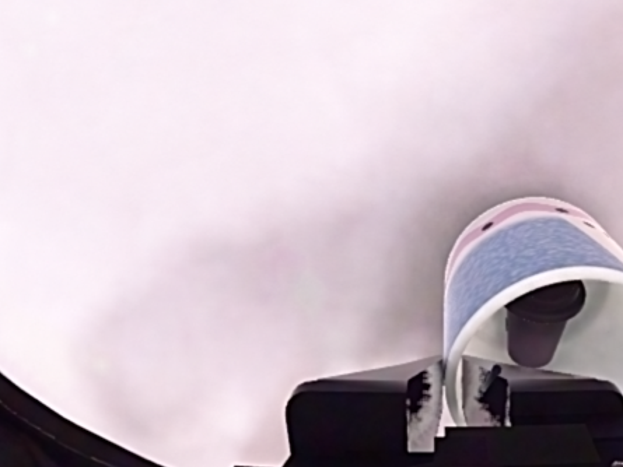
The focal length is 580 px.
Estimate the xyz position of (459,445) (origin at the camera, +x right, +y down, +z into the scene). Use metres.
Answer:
(0.027, 0.040, 0.101)

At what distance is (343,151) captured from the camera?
24.5 cm

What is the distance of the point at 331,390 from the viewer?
0.12m

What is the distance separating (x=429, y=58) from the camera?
0.731ft

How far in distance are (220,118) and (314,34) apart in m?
0.05

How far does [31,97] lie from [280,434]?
215mm

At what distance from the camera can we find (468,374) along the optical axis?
0.551 ft

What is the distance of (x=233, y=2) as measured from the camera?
0.746ft

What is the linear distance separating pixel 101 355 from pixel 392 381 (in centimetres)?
21.2

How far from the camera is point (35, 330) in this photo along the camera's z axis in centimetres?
29.2

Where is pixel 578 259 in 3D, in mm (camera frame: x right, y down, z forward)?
(81, 7, 162)

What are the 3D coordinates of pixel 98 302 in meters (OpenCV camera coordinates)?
(-0.111, 0.033, 0.287)

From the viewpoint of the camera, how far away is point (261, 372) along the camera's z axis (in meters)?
0.29

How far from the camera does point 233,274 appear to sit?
278 millimetres

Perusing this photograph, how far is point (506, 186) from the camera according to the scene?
237 mm
